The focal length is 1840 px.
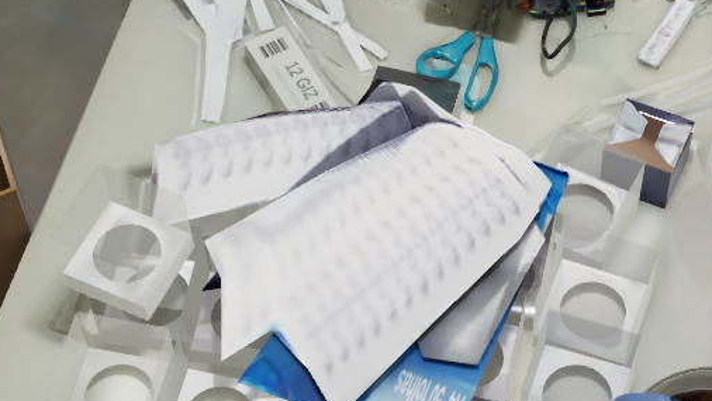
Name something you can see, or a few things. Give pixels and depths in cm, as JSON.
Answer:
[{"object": "clear box", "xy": [110, 235], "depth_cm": 167.5}]

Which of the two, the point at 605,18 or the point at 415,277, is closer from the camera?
the point at 415,277

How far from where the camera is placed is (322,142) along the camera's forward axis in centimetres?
182.4

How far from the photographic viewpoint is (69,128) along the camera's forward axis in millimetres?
2915

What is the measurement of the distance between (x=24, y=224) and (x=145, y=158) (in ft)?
0.48

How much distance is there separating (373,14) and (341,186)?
1.076 feet

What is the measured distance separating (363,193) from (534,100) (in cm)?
28.4

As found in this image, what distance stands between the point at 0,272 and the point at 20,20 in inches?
46.36

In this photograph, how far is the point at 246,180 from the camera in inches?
71.01

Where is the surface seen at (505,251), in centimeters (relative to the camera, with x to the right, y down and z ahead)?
(14.1, 4.8, 171.9)

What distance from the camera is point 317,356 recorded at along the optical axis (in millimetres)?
1690

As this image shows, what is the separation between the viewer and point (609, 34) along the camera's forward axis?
2.01 meters

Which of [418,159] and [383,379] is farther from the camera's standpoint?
[418,159]

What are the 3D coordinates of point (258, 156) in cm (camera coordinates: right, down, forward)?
(-9.7, -4.3, 181.8)

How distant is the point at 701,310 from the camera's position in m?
1.82

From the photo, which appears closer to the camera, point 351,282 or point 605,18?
point 351,282

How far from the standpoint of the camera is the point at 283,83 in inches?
76.39

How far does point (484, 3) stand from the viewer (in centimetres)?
203.0
